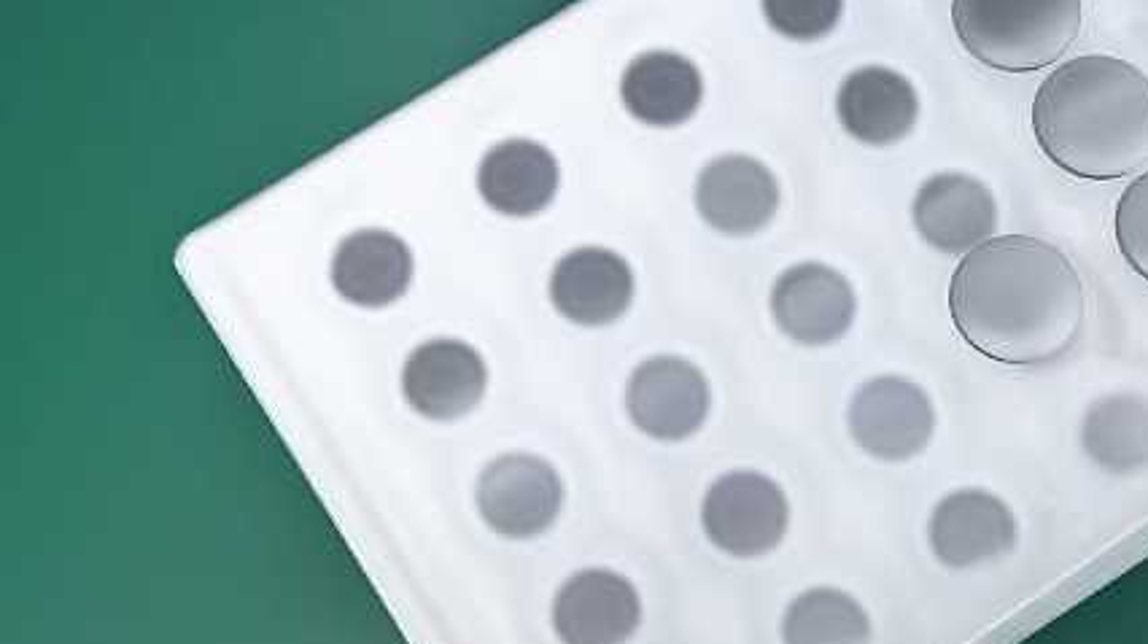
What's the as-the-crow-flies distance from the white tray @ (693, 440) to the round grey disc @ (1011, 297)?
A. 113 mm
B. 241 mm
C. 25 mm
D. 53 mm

D.

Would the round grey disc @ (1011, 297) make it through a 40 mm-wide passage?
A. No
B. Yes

B.

